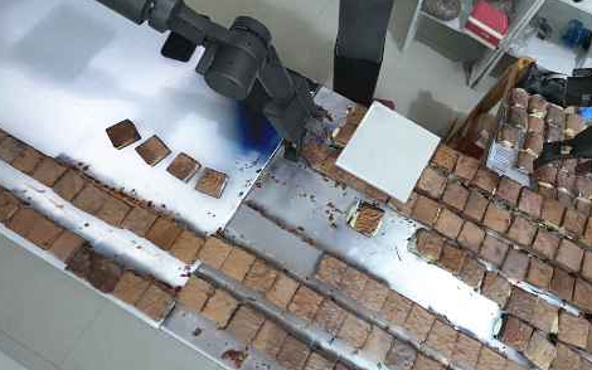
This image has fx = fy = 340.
More than 6 ft between the camera and point [437, 141]? Write 1 for yes and 0 for no.
0
Distance between point [333, 13] and point [113, 350] please
(in feet) Tell me briefly.
Close to 6.6 ft.
depth check: point [239, 225] vs point [113, 350], which is farther
Tell me briefly.
Looks like point [113, 350].
Can you tell how far point [333, 13] is from the camera in feet? Tell me briefly.
6.5 ft, roughly.
How much extra distance from the camera does point [129, 349] have compared with point [513, 118] in feet? Tell me briefly.
Close to 2.3 ft.
How much distance separates the camera from point [466, 121] in feet? Tell me briefly.
Point [466, 121] sits about 4.6 ft away.
Compute the norm of the vector from point [437, 141] to point [513, 118]. (in feet) Tell me briefly.
1.1 ft
